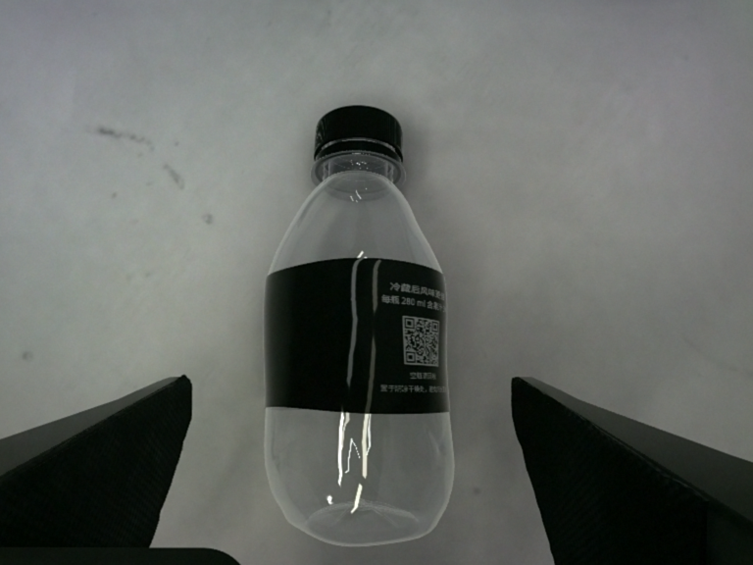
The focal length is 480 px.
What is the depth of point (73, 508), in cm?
8.1
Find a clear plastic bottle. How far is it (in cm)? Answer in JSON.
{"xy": [334, 420], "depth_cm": 12.5}
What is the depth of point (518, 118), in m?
0.195
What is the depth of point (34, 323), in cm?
19.6
